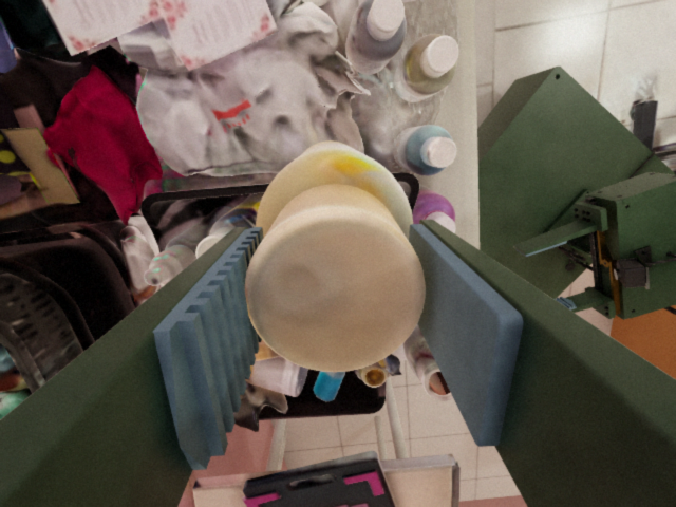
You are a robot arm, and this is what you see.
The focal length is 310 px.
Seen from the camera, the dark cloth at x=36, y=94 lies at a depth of 36.9 cm.
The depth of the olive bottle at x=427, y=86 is 31.9 cm.
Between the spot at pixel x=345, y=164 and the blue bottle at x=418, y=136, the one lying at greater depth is the blue bottle at x=418, y=136.
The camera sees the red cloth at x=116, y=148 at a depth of 36.1 cm.
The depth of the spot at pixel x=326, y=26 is 30.9 cm.
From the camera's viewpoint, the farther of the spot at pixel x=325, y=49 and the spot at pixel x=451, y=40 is the spot at pixel x=325, y=49.
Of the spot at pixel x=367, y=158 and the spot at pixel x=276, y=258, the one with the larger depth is the spot at pixel x=367, y=158.
